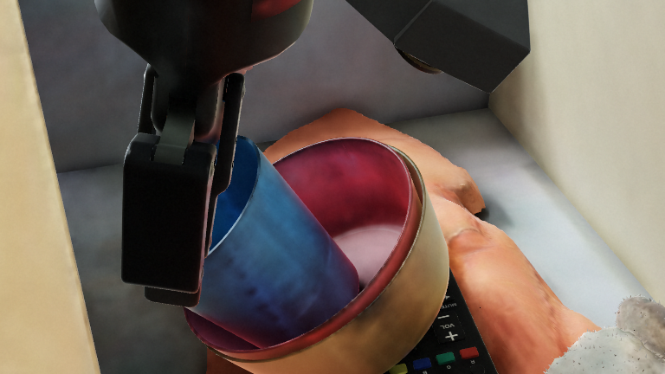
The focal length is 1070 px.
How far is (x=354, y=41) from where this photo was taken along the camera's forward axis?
2.163ft

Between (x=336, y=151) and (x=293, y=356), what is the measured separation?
117 mm

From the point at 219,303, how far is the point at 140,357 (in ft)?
0.303

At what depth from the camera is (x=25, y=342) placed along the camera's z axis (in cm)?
20.5

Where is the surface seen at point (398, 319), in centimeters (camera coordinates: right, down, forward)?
(2.7, 5.5, 44.4)

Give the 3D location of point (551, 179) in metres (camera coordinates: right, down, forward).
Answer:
(0.133, -0.004, 0.651)

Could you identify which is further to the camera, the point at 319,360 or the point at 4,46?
the point at 319,360

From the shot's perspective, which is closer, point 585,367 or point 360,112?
point 585,367

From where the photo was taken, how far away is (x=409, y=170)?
1.585ft

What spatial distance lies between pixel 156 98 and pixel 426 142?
348mm

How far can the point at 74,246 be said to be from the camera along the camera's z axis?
0.588 m

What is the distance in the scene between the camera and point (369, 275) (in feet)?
1.649

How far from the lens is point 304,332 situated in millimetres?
470

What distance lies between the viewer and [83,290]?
0.558 m

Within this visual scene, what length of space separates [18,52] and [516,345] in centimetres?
27.7

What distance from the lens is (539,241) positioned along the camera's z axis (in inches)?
23.64

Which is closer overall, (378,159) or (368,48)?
(378,159)

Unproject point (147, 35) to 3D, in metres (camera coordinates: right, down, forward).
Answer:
(-0.059, -0.048, 0.340)

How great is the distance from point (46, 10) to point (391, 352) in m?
0.281

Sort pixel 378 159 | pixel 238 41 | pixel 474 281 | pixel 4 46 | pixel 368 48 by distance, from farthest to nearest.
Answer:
pixel 368 48
pixel 474 281
pixel 378 159
pixel 238 41
pixel 4 46

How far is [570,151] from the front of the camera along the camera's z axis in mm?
623

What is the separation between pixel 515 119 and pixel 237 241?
30.7 cm

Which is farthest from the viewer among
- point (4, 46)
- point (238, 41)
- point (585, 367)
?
point (585, 367)
